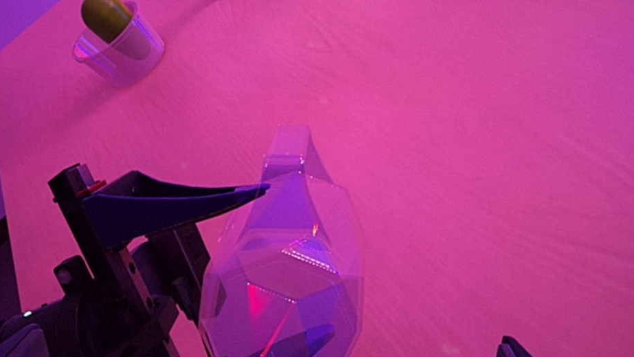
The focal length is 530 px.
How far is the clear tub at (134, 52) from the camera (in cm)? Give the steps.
Actual size ≈ 10.0 cm
Edges: (90, 68), (151, 26)
Apparent size = sqrt((151 - 90)^2 + (68 - 26)^2) = 74 px
Depth = focal length * actual size / apparent size = 530 * 10.0 / 74 = 71.6 cm
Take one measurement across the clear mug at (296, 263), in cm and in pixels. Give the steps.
Actual size ≈ 6.6 cm
Edges: (211, 259), (366, 267)
Apparent size = sqrt((366 - 211)^2 + (267 - 259)^2) = 155 px
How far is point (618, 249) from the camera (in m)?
0.322
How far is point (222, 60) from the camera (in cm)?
66.6
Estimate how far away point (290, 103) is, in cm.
55.3
